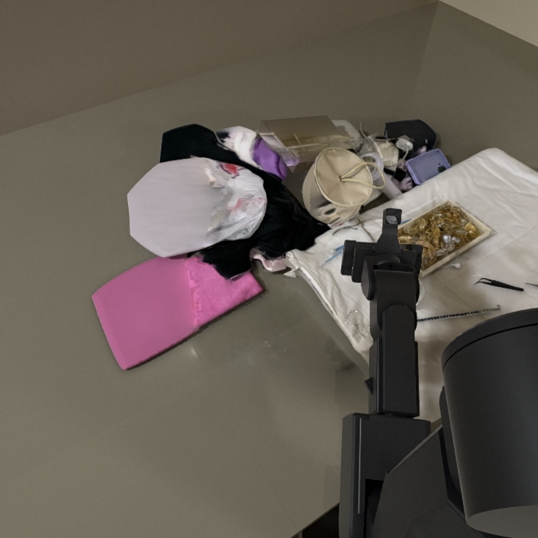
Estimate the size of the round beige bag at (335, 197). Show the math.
Physical size ≈ 16.9 cm
Edges: (323, 222), (358, 155)
Size in the image = √((358 − 323)² + (222 − 155)²) = 76 px
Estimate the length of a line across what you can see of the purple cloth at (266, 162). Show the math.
Physical size ≈ 5.5 cm
Edges: (261, 169), (277, 151)
Size in the image = √((277 − 261)² + (169 − 151)²) = 24 px
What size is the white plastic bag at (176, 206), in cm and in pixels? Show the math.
Physical size ≈ 32.2 cm
Edges: (129, 216), (264, 189)
Size in the image = √((264 − 129)² + (216 − 189)²) = 138 px
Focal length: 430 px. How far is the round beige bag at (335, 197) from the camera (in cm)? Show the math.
Depth = focal length × physical size ÷ size in the image = 430 × 16.9 ÷ 76 = 95.6 cm
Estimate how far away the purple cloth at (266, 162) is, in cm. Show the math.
Depth = focal length × physical size ÷ size in the image = 430 × 5.5 ÷ 24 = 98.5 cm
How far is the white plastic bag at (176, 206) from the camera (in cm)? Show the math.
Depth = focal length × physical size ÷ size in the image = 430 × 32.2 ÷ 138 = 100.3 cm
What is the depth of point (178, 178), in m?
1.02
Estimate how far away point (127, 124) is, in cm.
131.9
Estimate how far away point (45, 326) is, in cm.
88.7
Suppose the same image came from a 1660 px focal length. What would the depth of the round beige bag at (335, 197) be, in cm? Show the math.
Depth = focal length × physical size ÷ size in the image = 1660 × 16.9 ÷ 76 = 369.1 cm
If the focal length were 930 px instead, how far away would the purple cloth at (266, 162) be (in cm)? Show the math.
Depth = focal length × physical size ÷ size in the image = 930 × 5.5 ÷ 24 = 213.1 cm
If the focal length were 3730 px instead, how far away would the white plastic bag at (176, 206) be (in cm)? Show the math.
Depth = focal length × physical size ÷ size in the image = 3730 × 32.2 ÷ 138 = 870.3 cm
